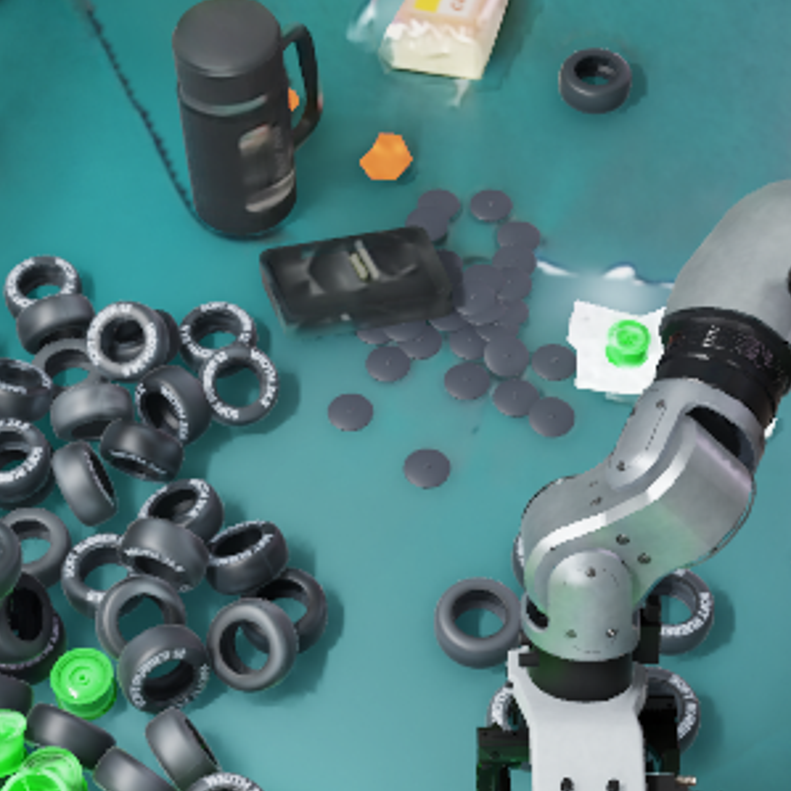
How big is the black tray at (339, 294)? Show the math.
Real size: about 11.3 cm
Edges: (267, 297), (444, 269)
Apparent size = sqrt((444 - 267)^2 + (297 - 269)^2) = 179 px
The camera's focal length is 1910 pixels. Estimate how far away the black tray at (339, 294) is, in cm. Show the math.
Depth = focal length * real size / apparent size = 1910 * 11.3 / 179 = 120.6 cm
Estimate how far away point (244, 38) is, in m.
1.163
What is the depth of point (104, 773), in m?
0.974
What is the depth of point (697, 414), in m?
0.843
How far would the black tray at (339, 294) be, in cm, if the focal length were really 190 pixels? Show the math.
Depth = focal length * real size / apparent size = 190 * 11.3 / 179 = 12.0 cm
